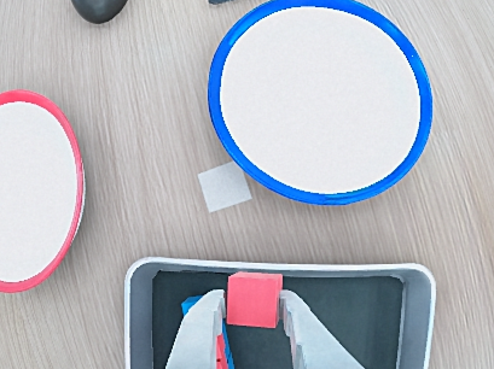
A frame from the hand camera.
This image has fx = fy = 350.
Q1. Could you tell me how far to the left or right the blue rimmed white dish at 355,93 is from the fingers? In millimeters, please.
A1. Right 76 mm

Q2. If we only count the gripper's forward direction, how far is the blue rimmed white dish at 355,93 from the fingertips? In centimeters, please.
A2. 11.7 cm

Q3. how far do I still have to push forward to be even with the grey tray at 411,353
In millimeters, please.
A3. 30 mm

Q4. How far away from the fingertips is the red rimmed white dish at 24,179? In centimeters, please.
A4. 19.9 cm

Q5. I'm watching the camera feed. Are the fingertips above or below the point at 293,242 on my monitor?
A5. Below

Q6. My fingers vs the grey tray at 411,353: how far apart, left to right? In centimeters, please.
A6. Right 11.0 cm

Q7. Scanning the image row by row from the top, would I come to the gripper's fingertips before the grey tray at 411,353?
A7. Yes

